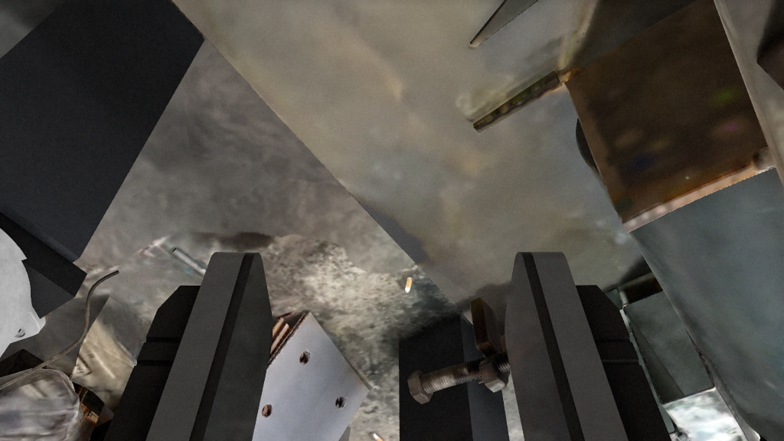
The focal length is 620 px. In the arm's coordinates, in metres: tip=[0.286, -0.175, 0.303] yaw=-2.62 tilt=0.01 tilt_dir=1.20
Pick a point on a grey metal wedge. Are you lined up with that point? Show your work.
Grey metal wedge: at (508, 11)
Where the gripper would land: above the picture
Offset right in the picture ~ 0.068 m
Offset up in the picture ~ -0.064 m
Picture right, in the arm's axes = (cos(yaw), sin(yaw)) = (cos(-2.62), sin(-2.62)) = (-0.867, -0.498)
Picture up, in the arm's axes = (-sin(yaw), cos(yaw)) = (0.498, -0.867)
Move = offset right * picture right + offset up * picture up = 0.068 * (-0.867, -0.498) + (-0.064) * (0.498, -0.867) = (-0.091, 0.022) m
Goal = tip + move = (0.286, -0.175) + (-0.091, 0.022) = (0.195, -0.153) m
Length of the move = sqrt((-0.091)**2 + 0.022**2) = 0.094 m
Lined up (within 0.02 m)? 0.094 >= 0.02, so no
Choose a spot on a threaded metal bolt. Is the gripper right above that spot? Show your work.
Threaded metal bolt: at (446, 379)
Where the gripper would land: above the picture
Offset right in the picture ~ 0.043 m
Offset up in the picture ~ -0.341 m
Picture right, in the arm's axes = (cos(yaw), sin(yaw)) = (cos(-2.62), sin(-2.62)) = (-0.867, -0.498)
Picture up, in the arm's axes = (-sin(yaw), cos(yaw)) = (0.498, -0.867)
Move = offset right * picture right + offset up * picture up = 0.043 * (-0.867, -0.498) + (-0.341) * (0.498, -0.867) = (-0.207, 0.274) m
Goal = tip + move = (0.286, -0.175) + (-0.207, 0.274) = (0.079, 0.099) m
Length of the move = sqrt((-0.207)**2 + 0.274**2) = 0.343 m
Lined up (within 0.02 m)? 0.343 >= 0.02, so no
